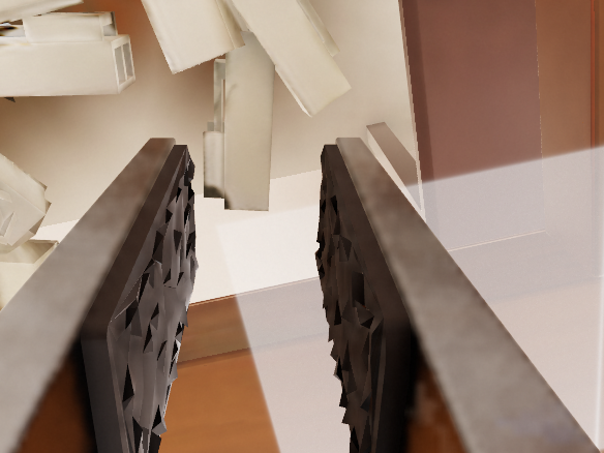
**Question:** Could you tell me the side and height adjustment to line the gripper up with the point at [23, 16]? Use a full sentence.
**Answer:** Before approaching the point at [23, 16], the arm must first move 3.4 cm to the left and 2.9 cm up.

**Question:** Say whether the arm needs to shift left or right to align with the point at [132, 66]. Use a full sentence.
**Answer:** The lateral correction needed for the point at [132, 66] is to the left.

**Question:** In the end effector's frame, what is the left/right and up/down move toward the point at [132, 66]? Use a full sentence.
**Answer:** In the gripper's own frame, pointing the fingers straight at the point at [132, 66] calls for a shift of 2.0 cm to the left and 2.1 cm up.

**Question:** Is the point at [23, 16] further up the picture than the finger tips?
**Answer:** Yes.

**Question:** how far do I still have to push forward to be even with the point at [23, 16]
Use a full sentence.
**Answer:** For the fingertips to be even with the point at [23, 16], the arm must advance 0.6 cm.

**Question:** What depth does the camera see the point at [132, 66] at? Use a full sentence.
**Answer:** The depth of the point at [132, 66] is 9.4 cm.

